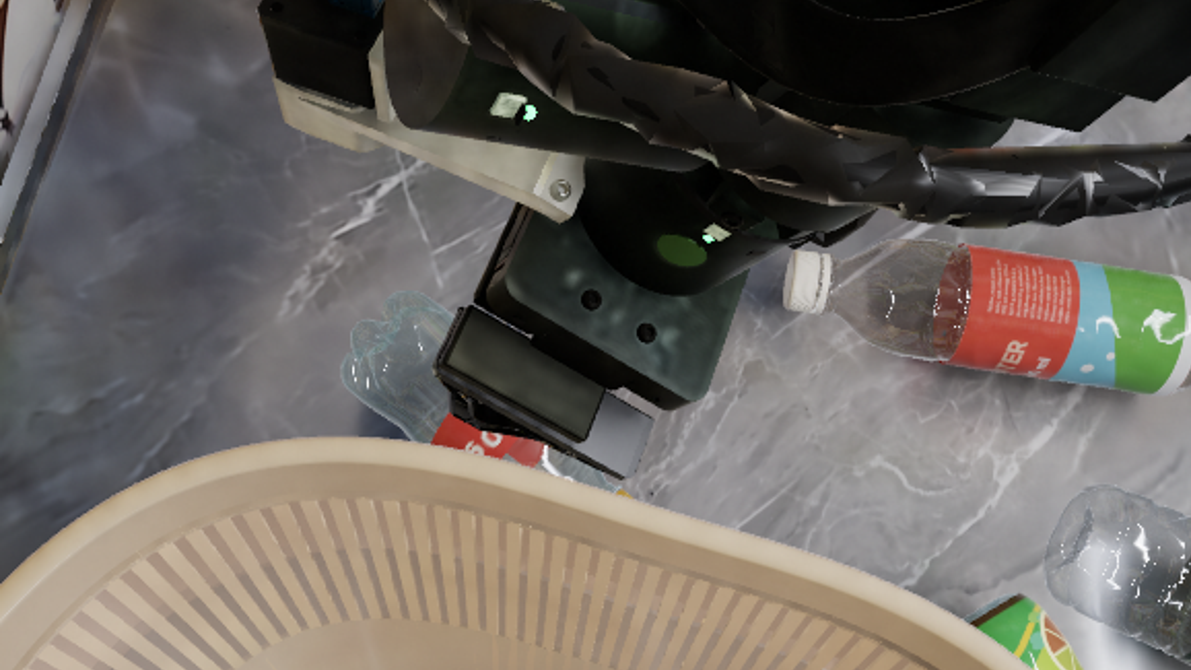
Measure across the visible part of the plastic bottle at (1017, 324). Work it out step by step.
Actual size ≈ 6.0 cm
Edges: (1010, 374), (1029, 253)
Size in pixels = √((1029 - 1010)² + (374 - 253)²) = 122 px
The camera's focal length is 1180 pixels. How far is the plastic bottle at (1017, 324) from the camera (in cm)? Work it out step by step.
Depth = focal length · actual size / size in pixels = 1180 · 6.0 / 122 = 58.0 cm
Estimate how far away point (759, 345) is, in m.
0.60
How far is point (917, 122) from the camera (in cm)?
23.7
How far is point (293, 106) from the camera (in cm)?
32.0
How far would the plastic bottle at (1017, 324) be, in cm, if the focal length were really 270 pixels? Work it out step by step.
Depth = focal length · actual size / size in pixels = 270 · 6.0 / 122 = 13.3 cm
